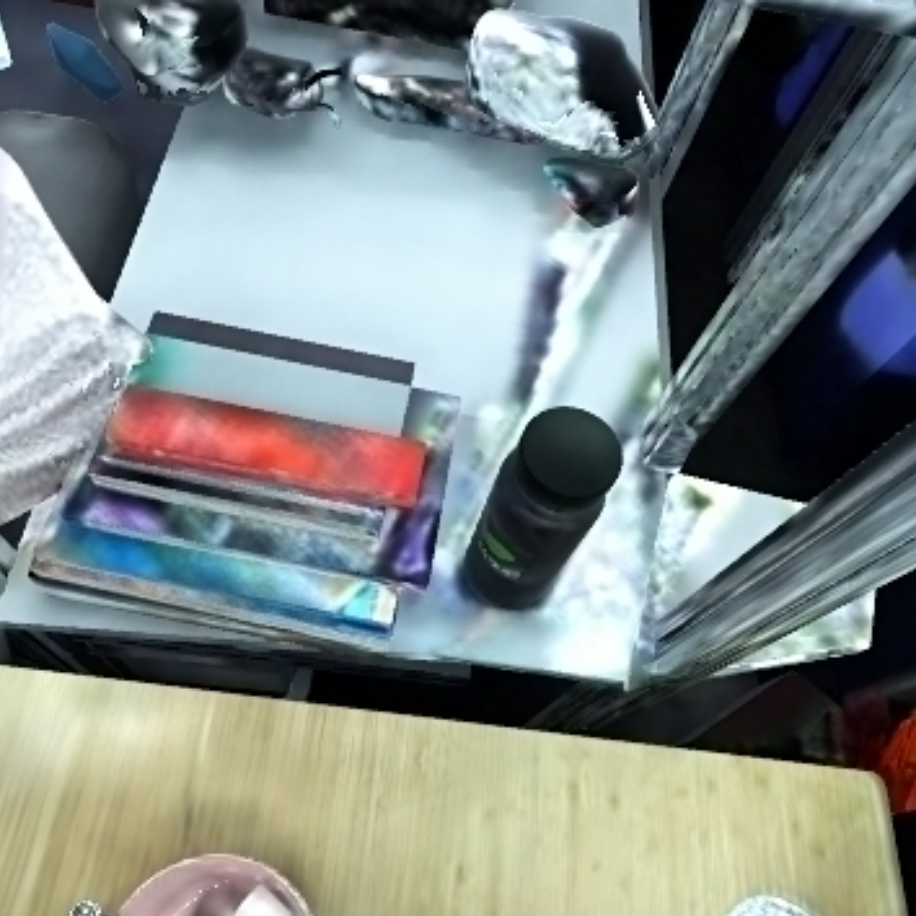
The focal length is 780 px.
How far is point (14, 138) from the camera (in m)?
0.85
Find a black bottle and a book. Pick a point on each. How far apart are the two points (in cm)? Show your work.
Black bottle: pixel (511, 570), depth ≈ 60.5 cm
Book: pixel (94, 508), depth ≈ 57.3 cm
Gap across the image ≈ 31.3 cm
Depth gap = 60.5 - 57.3 = 3.2 cm
Distance = √(gap across the image² + depth gap²) = √(31.3² + 3.2²) = 31.5 cm
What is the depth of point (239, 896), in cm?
51.4
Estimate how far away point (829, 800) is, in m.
0.59
